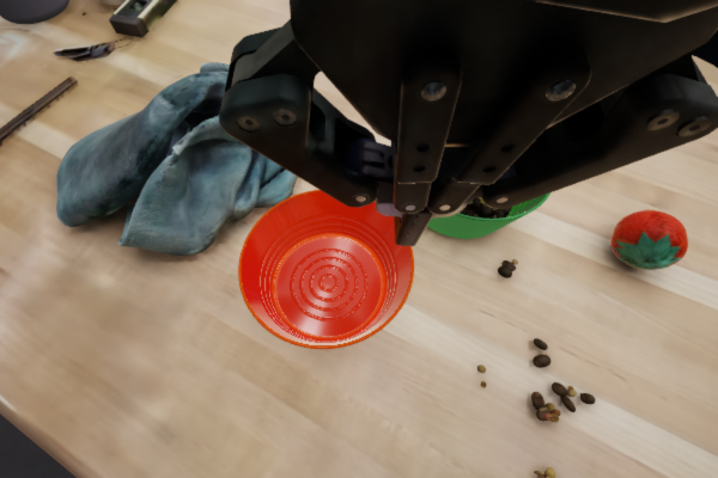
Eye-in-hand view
remaining stroke from the jaw tips to the spilt beans at (543,412): 3.9 inches
the spilt beans at (543,412) vertical offset from gripper line, gripper frame: 3.4 inches down
Wrist camera up/down from the gripper's centerline toward pixel (639,390): down
TCP to the red toy along tool axis: 3.0 inches
pixel (472,415) gripper-relative location: 2.3 inches right, 3.5 inches down, 4.2 inches forward
pixel (639,390) approach depth from the gripper tips: 4.1 inches
end effector tip to pixel (260,171) distance: 7.1 inches
left or right from the gripper to the red toy: right
